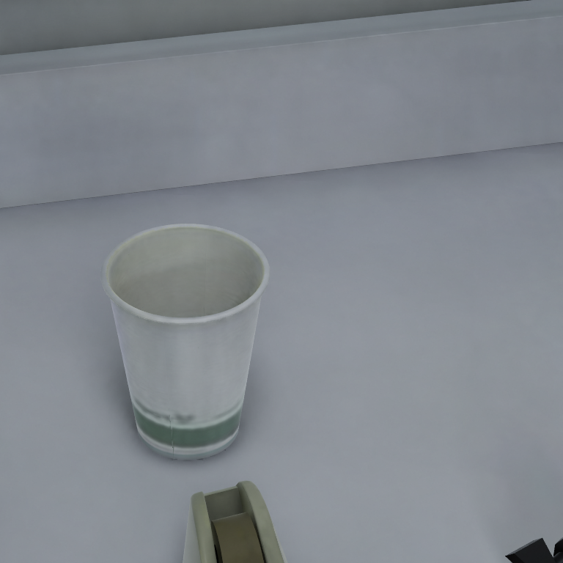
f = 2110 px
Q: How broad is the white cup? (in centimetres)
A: 7.5 centimetres.
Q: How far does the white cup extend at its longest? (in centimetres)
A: 12.6 centimetres.
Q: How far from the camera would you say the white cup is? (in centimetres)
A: 110.4 centimetres.
